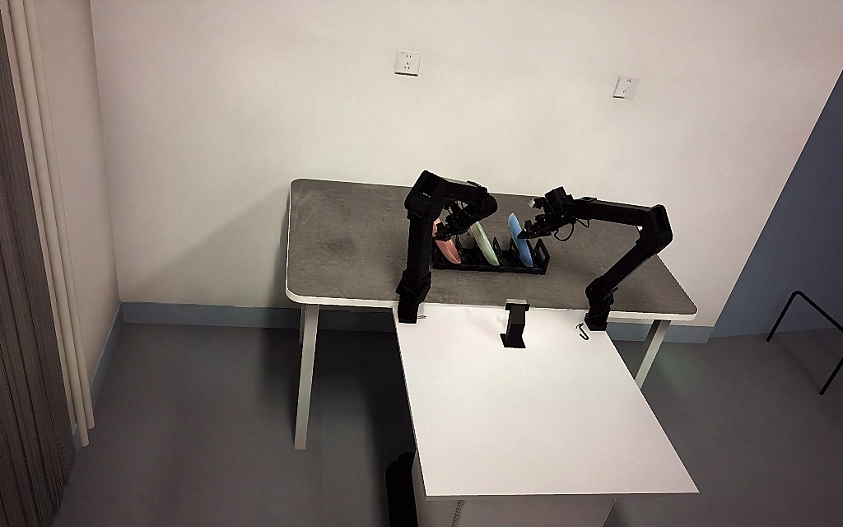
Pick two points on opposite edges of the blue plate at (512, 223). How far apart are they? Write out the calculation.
True size ≈ 18.4 cm
Edges: (509, 215), (529, 266)
Apparent size = √((529 − 509)² + (266 − 215)²) = 55 px
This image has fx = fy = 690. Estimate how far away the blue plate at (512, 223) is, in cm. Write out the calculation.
Distance = focal length × true size ÷ apparent size = 690 × 18.4 ÷ 55 = 230.8 cm
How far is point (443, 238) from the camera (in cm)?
212.5
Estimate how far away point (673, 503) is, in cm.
260.8
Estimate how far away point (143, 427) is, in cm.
250.8
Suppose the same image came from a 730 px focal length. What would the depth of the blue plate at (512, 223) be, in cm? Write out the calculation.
Distance = focal length × true size ÷ apparent size = 730 × 18.4 ÷ 55 = 244.2 cm
